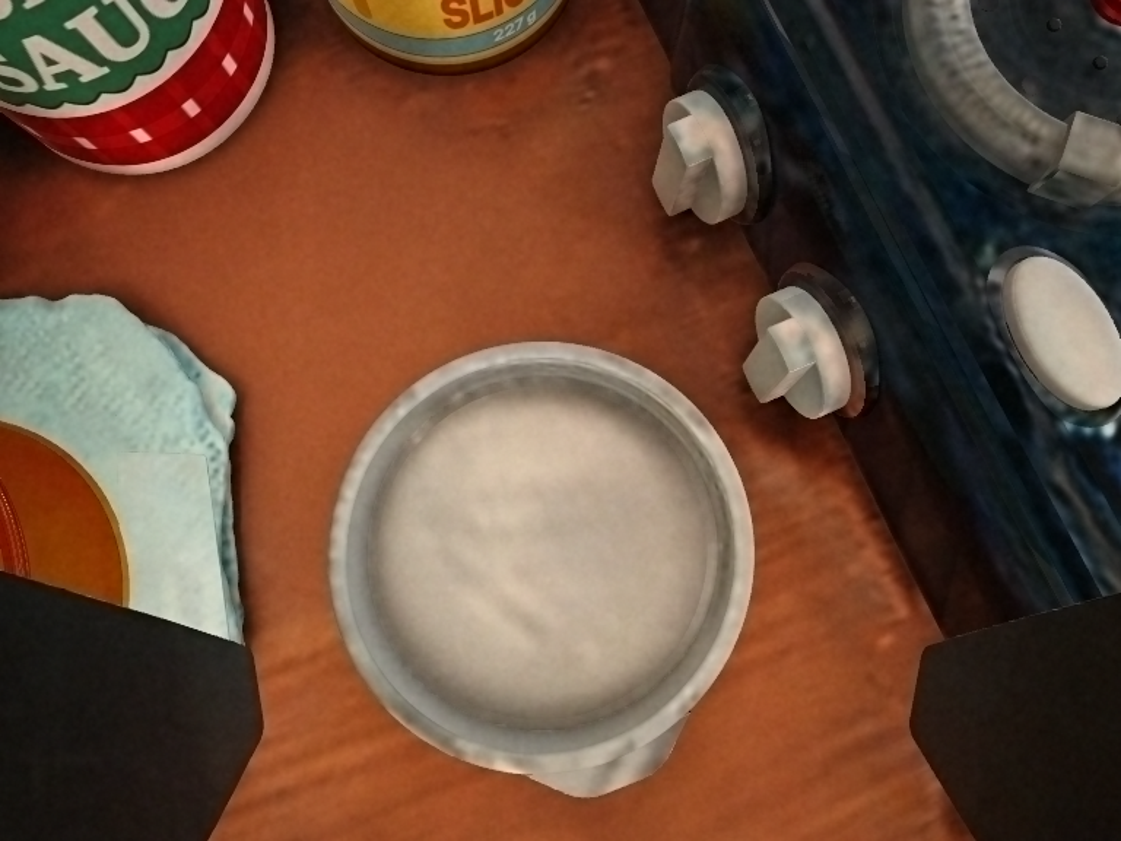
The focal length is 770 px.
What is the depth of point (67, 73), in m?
0.15
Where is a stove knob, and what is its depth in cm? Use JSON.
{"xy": [711, 183], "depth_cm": 16.5}
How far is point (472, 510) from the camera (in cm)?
13.2
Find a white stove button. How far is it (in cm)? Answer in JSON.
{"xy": [1082, 371], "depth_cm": 13.6}
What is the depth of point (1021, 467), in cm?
13.6
